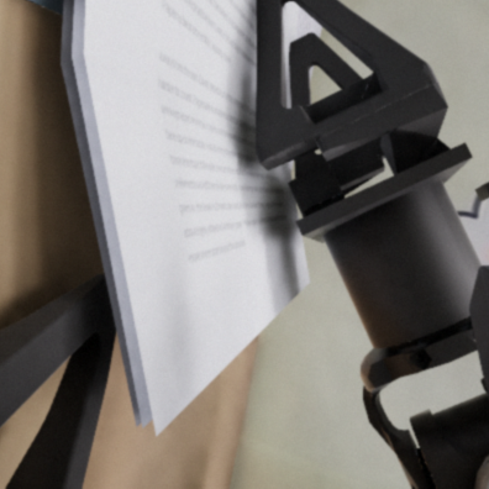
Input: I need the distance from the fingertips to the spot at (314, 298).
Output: Distance from the fingertips to the spot at (314, 298): 258 millimetres.
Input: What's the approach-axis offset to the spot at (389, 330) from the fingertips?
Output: The forward distance from the fingertips along the gripper's pointing direction to the spot at (389, 330) is 58 millimetres.
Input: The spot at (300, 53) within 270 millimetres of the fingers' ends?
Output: Yes
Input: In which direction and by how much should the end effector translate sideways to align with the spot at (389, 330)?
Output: The off-center distance of the spot at (389, 330) from the gripper centerline is 41 millimetres right.
